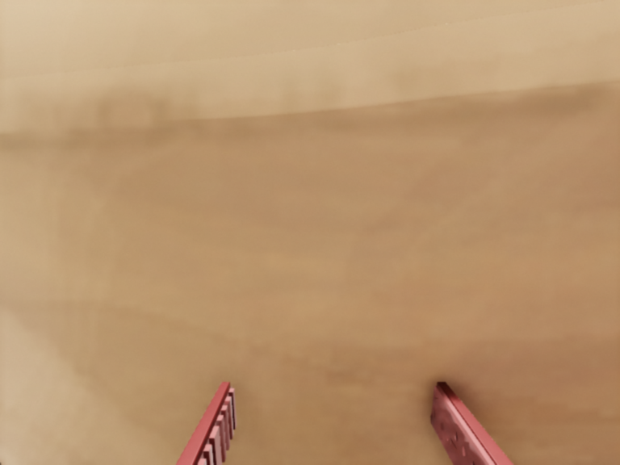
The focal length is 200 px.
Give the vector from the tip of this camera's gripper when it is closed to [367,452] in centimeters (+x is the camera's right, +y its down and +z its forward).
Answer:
(2.0, 3.6, 1.2)

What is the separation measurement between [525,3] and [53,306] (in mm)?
285

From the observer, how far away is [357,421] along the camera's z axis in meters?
0.107

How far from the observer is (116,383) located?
0.130 metres

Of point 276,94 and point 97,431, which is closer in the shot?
point 276,94

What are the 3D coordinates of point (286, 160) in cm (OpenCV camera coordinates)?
(-1.1, -3.6, 10.0)

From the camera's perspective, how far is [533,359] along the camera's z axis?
0.089 m

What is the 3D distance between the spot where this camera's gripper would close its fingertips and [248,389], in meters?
0.051

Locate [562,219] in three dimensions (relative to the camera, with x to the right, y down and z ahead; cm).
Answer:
(10.0, -0.5, 8.1)

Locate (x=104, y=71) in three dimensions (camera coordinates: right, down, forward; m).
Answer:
(-0.109, -0.086, 0.108)

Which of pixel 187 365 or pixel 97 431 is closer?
pixel 187 365

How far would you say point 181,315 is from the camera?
0.386 ft

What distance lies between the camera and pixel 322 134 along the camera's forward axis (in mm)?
95

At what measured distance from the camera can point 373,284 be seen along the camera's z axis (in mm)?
98

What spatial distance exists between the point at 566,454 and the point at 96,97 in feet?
0.947

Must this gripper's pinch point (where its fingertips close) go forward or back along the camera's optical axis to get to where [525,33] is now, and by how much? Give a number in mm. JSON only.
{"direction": "back", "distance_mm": 18}

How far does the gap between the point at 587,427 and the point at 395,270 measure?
10.5 centimetres

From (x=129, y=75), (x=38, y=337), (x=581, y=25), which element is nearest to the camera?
(x=581, y=25)

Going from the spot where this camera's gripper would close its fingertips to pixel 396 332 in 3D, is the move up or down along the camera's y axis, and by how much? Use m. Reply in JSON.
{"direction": "up", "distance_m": 0.033}

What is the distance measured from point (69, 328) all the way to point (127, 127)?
131 mm

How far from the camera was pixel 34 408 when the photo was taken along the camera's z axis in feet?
0.482

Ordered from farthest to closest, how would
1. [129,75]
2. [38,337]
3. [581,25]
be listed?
[38,337] > [129,75] > [581,25]

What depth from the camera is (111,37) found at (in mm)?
108

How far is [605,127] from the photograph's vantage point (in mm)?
75

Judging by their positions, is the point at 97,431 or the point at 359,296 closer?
the point at 359,296

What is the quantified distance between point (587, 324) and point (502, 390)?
0.145ft
